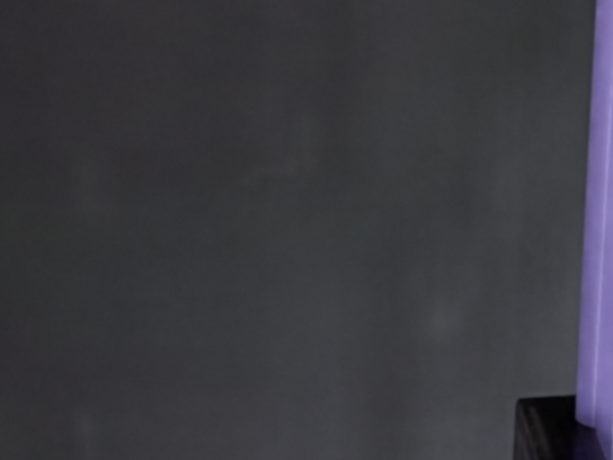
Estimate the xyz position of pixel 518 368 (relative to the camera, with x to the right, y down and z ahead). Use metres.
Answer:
(0.033, 0.022, 0.225)

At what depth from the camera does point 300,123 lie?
0.700 ft

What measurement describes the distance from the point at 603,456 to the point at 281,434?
0.276ft

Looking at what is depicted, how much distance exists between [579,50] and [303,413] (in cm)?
7.0

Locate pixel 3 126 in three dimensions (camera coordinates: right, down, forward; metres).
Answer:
(-0.044, -0.015, 0.213)

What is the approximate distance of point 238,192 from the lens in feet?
0.709

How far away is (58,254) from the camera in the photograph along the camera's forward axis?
0.218 meters

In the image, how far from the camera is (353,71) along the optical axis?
0.212 m

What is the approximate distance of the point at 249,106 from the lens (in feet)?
0.698

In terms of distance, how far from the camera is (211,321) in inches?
8.72

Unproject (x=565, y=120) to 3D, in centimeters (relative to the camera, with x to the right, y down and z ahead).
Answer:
(3.8, -1.6, 21.4)

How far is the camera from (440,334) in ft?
0.731

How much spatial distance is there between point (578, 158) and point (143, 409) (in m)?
0.077

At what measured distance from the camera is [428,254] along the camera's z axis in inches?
8.63

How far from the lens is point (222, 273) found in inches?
8.64
